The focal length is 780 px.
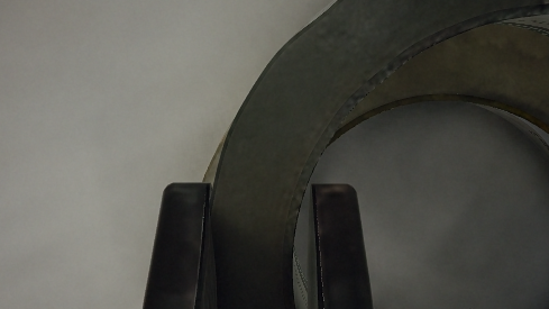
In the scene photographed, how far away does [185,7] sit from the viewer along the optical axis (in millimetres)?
190

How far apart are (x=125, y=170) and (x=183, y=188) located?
0.280ft

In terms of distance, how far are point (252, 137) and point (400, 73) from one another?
0.228 feet

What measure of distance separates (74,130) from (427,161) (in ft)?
0.292

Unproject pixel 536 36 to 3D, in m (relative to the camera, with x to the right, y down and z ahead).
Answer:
(0.057, -0.026, 0.169)

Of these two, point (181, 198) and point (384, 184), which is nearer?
point (181, 198)

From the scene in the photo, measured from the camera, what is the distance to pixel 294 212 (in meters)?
0.111

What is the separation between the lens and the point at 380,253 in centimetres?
19.9

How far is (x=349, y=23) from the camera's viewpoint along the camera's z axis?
10.7 centimetres

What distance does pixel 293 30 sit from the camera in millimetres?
191

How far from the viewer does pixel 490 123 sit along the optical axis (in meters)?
0.195

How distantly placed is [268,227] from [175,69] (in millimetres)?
90

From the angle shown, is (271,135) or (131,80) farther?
(131,80)

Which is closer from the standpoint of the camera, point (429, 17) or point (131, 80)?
point (429, 17)

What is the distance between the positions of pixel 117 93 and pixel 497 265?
10.6 cm

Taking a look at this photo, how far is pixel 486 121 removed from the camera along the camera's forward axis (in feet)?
0.641

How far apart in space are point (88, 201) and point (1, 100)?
0.108ft

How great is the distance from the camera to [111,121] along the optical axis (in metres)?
0.194

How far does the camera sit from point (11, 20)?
0.190 metres

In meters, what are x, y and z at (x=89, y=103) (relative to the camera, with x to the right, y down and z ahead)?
(-0.046, -0.013, 0.193)

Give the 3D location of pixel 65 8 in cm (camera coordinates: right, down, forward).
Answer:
(-5.1, -3.6, 19.0)
